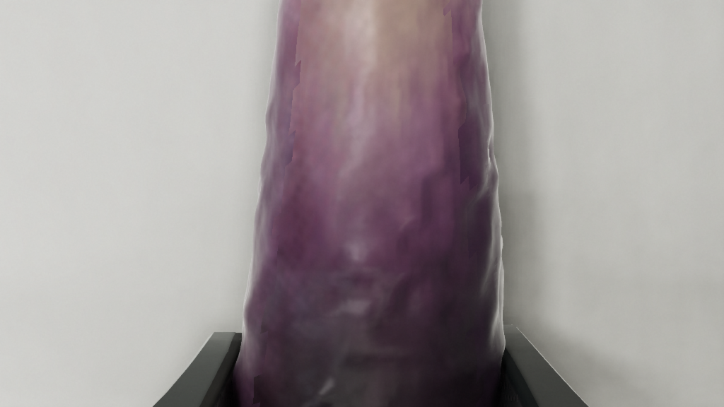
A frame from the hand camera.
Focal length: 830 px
Query: How far is the spot at (386, 160) from where the picture was taken, in centimeters? Number only.
Result: 11.3
Query: What's the depth of the spot at (28, 307) in this frame, in centimeters? Number only.
Result: 16.6
Query: Are the camera and the spot at (660, 358) separated by more than 10 centimeters? Write 1 for yes and 0 for no.
Result: 1
